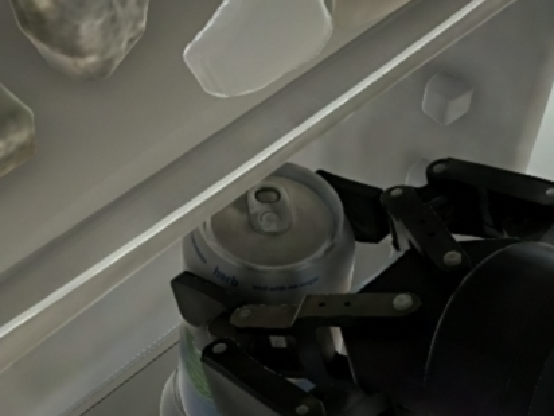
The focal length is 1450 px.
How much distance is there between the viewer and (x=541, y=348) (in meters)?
0.424

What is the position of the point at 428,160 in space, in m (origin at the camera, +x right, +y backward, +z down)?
(0.074, -0.716, -0.023)

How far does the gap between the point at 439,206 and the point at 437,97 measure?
5.05 inches

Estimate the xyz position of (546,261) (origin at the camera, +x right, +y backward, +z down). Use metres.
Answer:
(0.083, -0.448, 0.017)

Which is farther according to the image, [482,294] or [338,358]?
[338,358]

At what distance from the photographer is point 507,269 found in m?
0.447

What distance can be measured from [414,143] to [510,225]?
20.2 cm

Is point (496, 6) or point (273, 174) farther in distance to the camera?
point (273, 174)

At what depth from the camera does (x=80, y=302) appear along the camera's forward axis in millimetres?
373

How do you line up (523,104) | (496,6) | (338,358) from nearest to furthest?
(496,6), (338,358), (523,104)

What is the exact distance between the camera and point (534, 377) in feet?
1.384

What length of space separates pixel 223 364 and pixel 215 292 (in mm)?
43

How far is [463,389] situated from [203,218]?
0.101 meters

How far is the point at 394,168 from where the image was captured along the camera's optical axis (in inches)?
29.04

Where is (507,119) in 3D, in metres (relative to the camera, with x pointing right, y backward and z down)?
(0.105, -0.663, -0.040)

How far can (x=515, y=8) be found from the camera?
24.31 inches

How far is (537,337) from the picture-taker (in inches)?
16.77

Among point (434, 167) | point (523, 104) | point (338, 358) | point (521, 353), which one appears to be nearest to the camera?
point (521, 353)

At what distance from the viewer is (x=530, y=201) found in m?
0.515

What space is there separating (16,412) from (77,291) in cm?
30.1

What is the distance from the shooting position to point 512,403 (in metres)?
0.426

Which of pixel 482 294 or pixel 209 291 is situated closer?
pixel 482 294

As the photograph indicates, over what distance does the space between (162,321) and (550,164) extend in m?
1.734
